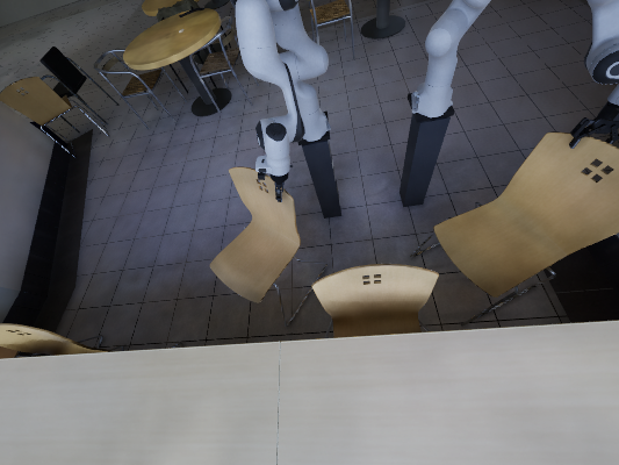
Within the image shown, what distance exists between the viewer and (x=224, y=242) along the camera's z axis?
2.022 metres

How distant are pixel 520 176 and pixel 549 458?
101.8 centimetres

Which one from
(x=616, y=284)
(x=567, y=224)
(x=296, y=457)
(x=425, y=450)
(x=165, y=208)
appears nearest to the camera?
(x=425, y=450)

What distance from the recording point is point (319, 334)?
59.98 inches

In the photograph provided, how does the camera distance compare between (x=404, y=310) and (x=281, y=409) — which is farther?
(x=404, y=310)

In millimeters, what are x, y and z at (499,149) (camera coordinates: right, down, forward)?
(1486, -651, 1874)

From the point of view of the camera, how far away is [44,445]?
85.4 centimetres

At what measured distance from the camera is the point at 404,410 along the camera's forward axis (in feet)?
2.244

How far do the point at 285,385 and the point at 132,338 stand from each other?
1.589m

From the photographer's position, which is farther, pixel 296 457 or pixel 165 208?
pixel 165 208

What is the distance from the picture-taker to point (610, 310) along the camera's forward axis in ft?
4.135

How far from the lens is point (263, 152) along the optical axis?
2.448 meters

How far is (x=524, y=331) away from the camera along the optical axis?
27.88 inches

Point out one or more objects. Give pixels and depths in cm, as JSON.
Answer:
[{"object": "wooden chair", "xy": [270, 221], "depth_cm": 140.4}]

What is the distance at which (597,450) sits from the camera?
0.570m

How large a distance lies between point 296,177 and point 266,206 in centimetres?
97.0

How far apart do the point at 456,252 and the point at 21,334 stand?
2.006 metres

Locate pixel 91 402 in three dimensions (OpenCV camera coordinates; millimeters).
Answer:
(-781, 608, 890)
